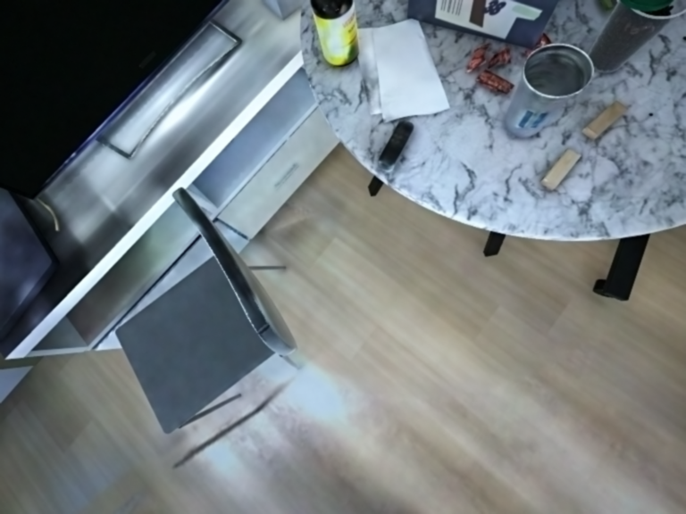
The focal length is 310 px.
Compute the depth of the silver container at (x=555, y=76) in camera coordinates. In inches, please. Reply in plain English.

Maybe 20.1 inches.

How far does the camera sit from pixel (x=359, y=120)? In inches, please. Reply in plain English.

The depth is 24.7 inches.

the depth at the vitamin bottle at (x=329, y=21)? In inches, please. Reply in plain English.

Approximately 21.9 inches.

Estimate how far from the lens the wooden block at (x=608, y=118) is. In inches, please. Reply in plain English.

Its depth is about 21.4 inches.

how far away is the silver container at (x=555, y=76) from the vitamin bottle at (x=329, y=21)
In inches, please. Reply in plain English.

Roughly 15.8 inches.

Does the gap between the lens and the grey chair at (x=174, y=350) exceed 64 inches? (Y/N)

N

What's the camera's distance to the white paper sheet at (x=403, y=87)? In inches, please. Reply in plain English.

Roughly 24.6 inches.

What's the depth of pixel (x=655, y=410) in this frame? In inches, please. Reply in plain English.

I'd estimate 42.3 inches.

